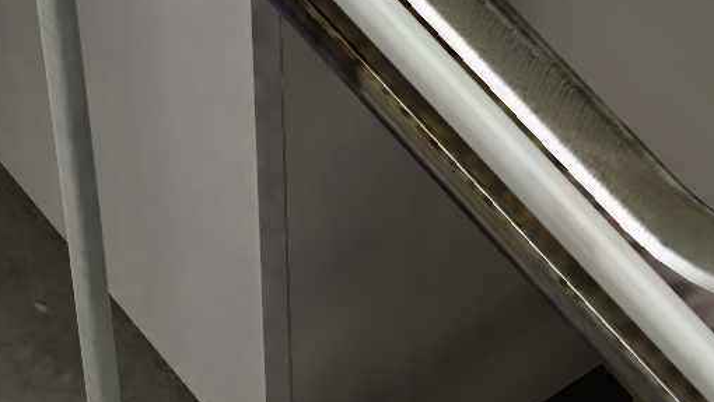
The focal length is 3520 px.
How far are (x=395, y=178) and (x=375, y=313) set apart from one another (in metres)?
0.125

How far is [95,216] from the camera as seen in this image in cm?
168.0

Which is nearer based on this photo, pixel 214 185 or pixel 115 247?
pixel 214 185

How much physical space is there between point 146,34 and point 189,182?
10.4 centimetres

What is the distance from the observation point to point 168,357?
2.125m

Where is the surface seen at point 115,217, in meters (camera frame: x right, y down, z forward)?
(-0.142, 0.010, 2.069)

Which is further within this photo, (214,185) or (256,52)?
(214,185)

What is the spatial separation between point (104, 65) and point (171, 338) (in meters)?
0.226

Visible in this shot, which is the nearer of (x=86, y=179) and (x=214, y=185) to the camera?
(x=86, y=179)

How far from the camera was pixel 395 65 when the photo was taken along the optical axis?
1.232 metres

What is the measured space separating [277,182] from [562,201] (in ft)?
2.184

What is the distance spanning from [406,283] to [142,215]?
15.7 cm

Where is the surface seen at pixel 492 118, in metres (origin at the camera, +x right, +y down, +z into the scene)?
(0.046, -0.028, 1.200)

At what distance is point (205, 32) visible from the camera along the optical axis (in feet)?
5.823

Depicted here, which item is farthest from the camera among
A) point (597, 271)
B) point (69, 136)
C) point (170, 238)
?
point (170, 238)

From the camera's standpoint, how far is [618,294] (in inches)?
46.16

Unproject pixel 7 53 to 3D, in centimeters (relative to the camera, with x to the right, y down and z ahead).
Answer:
(-20.6, -8.7, 208.3)

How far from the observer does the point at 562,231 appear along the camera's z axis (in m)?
1.184

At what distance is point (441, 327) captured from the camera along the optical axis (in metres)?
2.080

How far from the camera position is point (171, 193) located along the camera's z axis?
77.01 inches

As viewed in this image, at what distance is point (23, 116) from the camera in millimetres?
2123

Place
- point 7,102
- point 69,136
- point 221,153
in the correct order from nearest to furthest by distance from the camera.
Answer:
point 69,136, point 221,153, point 7,102

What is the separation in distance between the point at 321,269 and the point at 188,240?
0.282 feet
